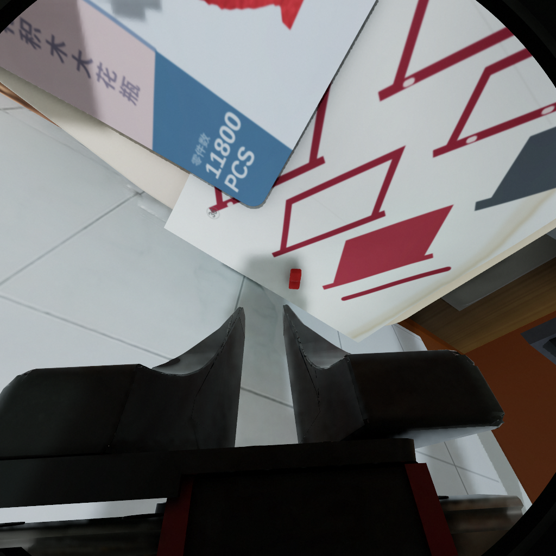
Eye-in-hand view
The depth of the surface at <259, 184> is 143 mm.
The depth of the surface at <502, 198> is 145 mm.
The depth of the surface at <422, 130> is 127 mm.
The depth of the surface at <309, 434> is 78 mm.
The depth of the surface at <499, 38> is 105 mm.
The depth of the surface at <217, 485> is 29 mm.
